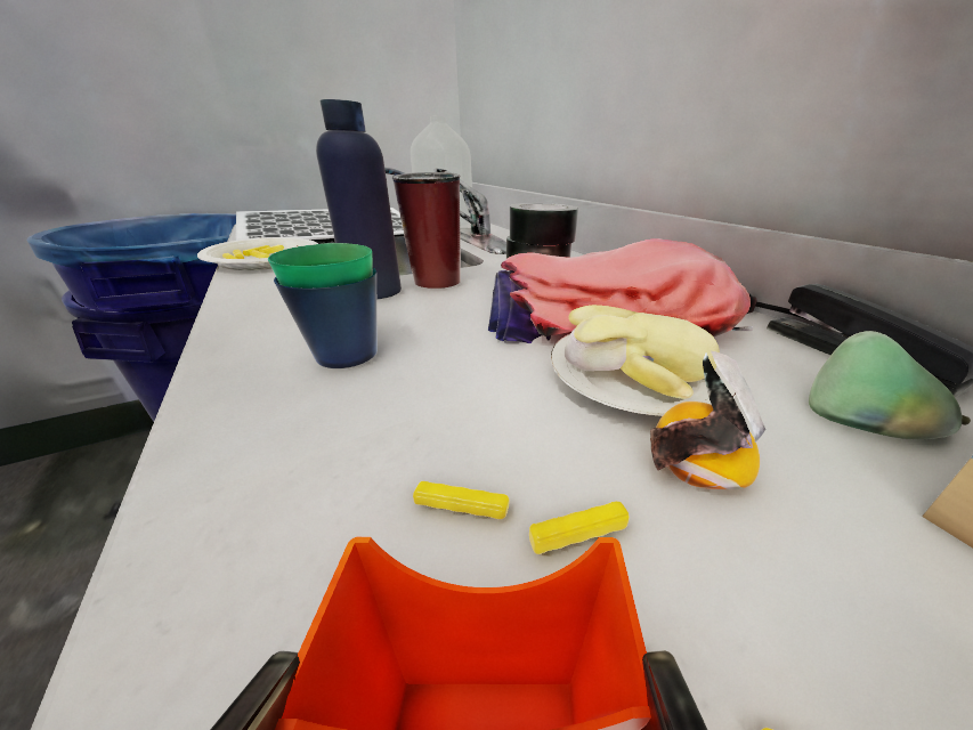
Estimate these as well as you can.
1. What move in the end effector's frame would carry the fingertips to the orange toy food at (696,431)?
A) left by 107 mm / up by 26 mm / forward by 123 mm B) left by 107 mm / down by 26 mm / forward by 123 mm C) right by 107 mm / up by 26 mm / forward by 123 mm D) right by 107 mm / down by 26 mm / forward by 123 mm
C
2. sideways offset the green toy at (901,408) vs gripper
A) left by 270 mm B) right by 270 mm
B
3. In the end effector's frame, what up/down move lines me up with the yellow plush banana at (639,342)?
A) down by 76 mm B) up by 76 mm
B
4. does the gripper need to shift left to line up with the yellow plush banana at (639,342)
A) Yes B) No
B
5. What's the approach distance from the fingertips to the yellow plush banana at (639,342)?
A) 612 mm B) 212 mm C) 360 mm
B
